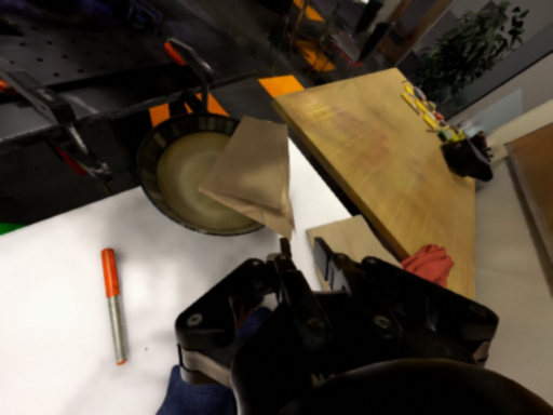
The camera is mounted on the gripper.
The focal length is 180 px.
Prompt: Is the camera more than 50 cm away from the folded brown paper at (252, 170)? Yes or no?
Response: no

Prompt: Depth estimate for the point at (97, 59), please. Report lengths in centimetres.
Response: 24.7

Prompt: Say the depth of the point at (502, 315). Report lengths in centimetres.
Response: 49.9

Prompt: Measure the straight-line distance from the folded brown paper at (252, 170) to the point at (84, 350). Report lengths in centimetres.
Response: 28.6

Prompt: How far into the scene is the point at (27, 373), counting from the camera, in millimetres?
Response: 180

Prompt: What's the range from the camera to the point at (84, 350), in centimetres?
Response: 20.1

